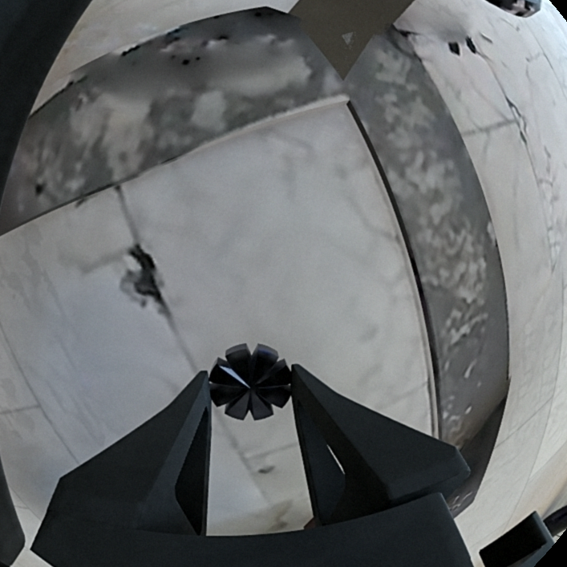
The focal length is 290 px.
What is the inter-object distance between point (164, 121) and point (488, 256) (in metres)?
0.210

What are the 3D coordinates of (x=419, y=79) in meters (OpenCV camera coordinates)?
(0.091, -0.123, 0.135)

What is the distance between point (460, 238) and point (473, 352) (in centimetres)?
7.9

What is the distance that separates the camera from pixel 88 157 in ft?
0.387

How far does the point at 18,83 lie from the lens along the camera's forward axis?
59mm

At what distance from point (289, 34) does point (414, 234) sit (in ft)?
0.440

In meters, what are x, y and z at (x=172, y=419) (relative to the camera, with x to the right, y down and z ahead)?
(-0.027, 0.035, 0.064)

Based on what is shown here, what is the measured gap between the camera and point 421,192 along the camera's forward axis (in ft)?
0.477

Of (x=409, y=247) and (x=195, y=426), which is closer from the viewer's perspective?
(x=195, y=426)

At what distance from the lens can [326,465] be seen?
0.280 feet

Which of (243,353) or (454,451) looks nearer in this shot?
(454,451)

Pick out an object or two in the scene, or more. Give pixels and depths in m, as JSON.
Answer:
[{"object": "black segmented disc", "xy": [251, 386], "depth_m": 0.108}]

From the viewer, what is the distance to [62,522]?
0.081 feet

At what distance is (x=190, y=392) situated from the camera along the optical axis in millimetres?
83

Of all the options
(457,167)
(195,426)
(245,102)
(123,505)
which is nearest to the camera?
(123,505)

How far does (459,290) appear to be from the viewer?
0.520 ft

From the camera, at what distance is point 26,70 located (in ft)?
0.191

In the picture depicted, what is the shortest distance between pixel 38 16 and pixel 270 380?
0.182 meters
